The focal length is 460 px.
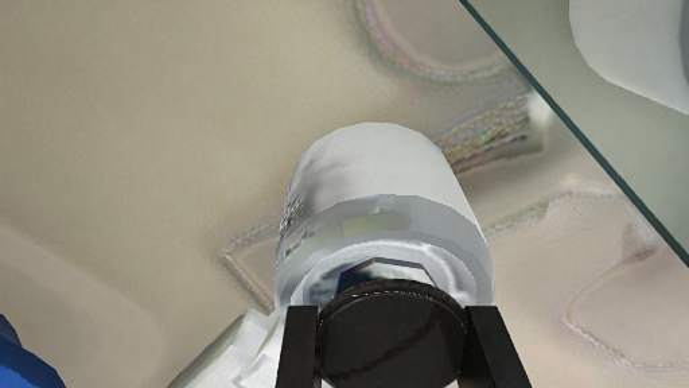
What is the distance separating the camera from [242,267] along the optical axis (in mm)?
171

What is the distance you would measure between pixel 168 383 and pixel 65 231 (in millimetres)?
86

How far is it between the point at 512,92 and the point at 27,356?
182 mm

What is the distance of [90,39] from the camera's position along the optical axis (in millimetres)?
130

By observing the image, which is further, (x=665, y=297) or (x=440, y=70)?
(x=665, y=297)

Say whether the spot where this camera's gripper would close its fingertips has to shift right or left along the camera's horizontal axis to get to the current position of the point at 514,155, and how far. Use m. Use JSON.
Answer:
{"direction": "right", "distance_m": 0.045}

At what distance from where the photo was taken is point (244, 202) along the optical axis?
0.515 feet

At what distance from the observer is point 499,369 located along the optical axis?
8.2 centimetres

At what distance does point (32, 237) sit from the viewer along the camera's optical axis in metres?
0.17

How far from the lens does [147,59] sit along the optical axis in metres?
0.13

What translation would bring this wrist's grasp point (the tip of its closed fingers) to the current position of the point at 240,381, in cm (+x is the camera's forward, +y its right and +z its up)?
(4.6, -4.4, -2.9)

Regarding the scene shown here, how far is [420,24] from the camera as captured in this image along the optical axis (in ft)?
0.42

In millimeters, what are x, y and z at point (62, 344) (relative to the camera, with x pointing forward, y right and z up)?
(193, -119, -63)

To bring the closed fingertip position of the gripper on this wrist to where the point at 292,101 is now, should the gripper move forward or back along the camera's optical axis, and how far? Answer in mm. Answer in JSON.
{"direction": "forward", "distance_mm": 35}

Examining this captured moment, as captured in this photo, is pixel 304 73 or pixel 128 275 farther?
pixel 128 275

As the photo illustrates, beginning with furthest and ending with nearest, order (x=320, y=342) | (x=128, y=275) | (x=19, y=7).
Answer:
(x=128, y=275)
(x=19, y=7)
(x=320, y=342)

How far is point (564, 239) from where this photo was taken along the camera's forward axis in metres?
0.16

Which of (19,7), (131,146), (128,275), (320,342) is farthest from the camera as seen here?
(128,275)

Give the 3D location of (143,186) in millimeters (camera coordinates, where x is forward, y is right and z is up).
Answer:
(154, -68, 2)

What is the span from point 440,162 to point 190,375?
0.12 meters

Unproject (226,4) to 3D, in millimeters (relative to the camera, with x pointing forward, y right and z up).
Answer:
(125, -32, 52)

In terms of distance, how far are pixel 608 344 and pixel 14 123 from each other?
0.24 metres

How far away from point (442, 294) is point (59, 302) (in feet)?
0.53

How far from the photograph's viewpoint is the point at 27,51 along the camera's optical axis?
0.431ft

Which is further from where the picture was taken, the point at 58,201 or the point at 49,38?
the point at 58,201

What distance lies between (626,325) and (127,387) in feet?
0.71

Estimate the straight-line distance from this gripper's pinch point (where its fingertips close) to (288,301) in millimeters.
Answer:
27
